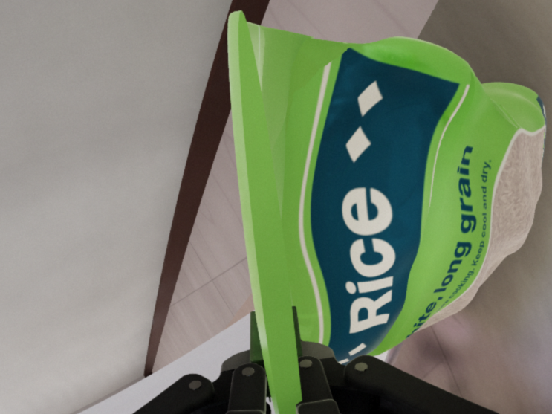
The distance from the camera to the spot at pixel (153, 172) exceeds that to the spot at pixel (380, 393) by 651 millimeters.
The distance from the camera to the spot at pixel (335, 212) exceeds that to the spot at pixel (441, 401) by 108 millimeters.
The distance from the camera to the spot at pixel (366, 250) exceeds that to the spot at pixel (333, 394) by 97 millimeters.
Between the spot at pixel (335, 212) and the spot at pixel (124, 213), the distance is 717 millimeters.
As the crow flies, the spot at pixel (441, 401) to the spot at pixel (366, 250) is 123 millimeters.
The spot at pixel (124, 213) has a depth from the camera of 784 millimeters.
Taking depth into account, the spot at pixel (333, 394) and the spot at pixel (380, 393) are 17 millimeters apart.
